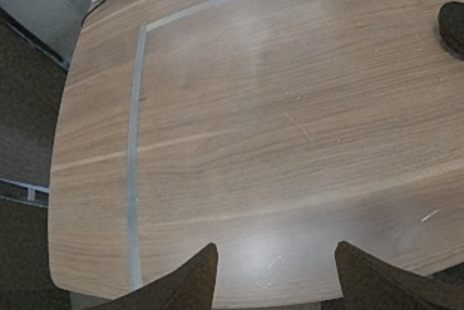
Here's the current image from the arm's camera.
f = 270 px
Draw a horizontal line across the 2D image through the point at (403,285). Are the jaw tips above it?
Yes.

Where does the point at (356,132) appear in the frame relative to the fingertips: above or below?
Above.

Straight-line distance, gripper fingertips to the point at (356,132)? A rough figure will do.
roughly 22 centimeters

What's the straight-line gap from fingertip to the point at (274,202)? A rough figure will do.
Approximately 18 centimeters.

